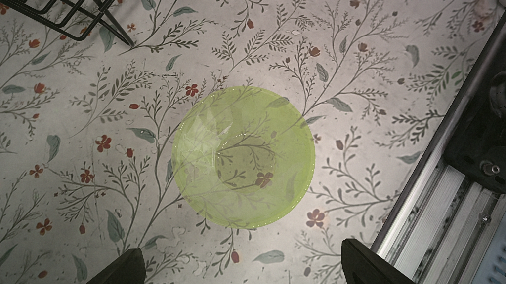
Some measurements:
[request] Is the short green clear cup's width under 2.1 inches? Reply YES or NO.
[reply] NO
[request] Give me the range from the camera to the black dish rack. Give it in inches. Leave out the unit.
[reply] 6.0
